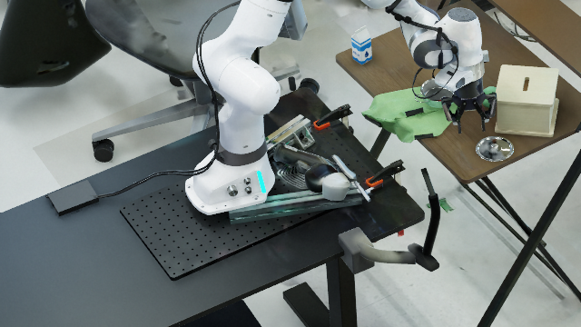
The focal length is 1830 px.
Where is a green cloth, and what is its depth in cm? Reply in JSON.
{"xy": [399, 106], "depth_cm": 482.2}
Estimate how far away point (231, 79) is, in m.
4.27
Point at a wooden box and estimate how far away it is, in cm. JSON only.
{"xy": [526, 114], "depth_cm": 467.3}
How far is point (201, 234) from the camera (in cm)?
449.2
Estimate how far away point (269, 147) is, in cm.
465.9
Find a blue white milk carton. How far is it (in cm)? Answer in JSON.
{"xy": [361, 50], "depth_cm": 494.2}
